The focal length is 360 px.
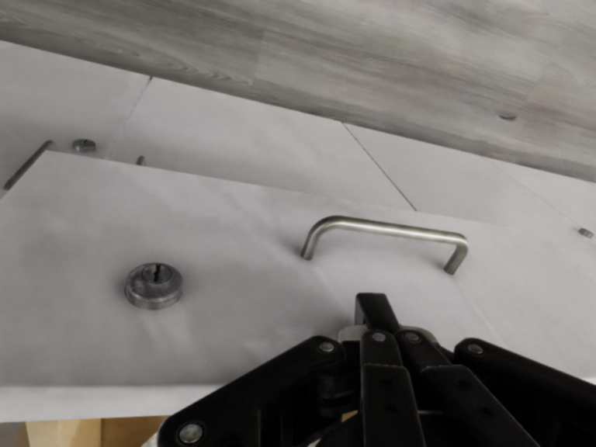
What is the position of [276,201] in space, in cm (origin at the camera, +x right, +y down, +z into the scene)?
(-1.5, -1.5, 24.8)

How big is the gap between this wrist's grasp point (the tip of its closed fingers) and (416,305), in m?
0.046

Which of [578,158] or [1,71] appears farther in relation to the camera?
[578,158]

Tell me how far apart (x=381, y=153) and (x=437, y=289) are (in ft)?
1.786

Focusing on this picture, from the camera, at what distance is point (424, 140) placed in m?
1.029

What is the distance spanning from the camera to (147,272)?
151 mm

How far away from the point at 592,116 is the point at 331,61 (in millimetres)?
855

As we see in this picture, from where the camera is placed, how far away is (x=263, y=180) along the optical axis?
47.0 cm

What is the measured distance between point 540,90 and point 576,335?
103.9 cm

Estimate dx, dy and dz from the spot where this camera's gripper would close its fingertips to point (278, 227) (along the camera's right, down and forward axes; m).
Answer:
(-0.045, -0.038, 0.056)

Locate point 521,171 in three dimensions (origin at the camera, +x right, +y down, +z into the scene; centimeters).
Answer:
(59.3, -13.9, 95.5)

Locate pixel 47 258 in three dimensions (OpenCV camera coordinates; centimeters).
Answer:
(-10.5, 1.4, 15.0)

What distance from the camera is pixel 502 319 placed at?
210 millimetres

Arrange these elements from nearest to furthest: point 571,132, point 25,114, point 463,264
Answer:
point 463,264, point 25,114, point 571,132

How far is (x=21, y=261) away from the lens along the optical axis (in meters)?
0.145

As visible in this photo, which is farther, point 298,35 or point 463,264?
point 298,35

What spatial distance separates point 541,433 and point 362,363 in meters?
0.050

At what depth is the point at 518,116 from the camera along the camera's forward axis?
1.042 m

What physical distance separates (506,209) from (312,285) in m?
0.606

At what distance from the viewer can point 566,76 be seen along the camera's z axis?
0.999m

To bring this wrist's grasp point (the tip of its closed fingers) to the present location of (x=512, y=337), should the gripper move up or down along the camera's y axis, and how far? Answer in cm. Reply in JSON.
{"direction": "down", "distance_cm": 2.2}

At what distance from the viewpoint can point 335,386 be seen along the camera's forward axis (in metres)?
0.109

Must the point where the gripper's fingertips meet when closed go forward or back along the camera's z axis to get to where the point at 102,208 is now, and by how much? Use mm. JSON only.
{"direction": "forward", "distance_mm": 22}

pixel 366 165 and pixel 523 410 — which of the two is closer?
pixel 523 410

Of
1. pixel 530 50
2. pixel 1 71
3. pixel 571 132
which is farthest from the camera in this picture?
pixel 571 132

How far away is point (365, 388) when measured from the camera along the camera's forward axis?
0.087 meters

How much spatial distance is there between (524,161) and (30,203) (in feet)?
4.271
